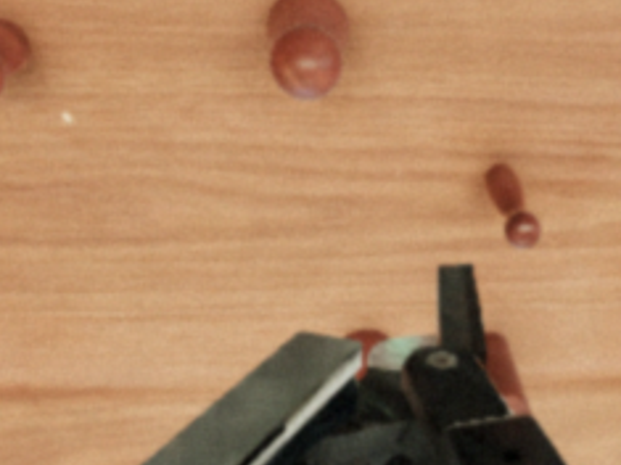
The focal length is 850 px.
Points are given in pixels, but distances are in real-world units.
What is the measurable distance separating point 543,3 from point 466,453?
36.1 centimetres

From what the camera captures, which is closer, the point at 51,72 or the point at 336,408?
the point at 336,408

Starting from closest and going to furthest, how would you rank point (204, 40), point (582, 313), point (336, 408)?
1. point (336, 408)
2. point (204, 40)
3. point (582, 313)

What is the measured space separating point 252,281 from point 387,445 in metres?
0.369

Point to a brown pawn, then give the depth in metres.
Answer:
(321,19), 0.394 metres

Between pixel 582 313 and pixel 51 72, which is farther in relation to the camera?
pixel 582 313

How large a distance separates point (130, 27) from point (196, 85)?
0.128ft

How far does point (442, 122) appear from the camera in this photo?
441 mm

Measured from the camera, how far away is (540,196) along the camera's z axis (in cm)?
45.8

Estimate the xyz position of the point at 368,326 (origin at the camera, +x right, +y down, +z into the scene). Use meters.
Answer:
(0.035, 0.055, 0.496)

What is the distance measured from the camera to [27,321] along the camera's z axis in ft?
1.633

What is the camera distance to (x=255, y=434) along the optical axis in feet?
0.328

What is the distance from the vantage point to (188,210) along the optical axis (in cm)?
46.6

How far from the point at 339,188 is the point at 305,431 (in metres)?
0.354

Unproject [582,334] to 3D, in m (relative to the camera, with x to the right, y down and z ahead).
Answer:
(0.165, 0.061, 0.496)

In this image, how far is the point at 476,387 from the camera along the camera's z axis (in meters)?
0.114

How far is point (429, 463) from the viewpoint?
12.1 cm

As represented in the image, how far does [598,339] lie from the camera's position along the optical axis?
19.60 inches
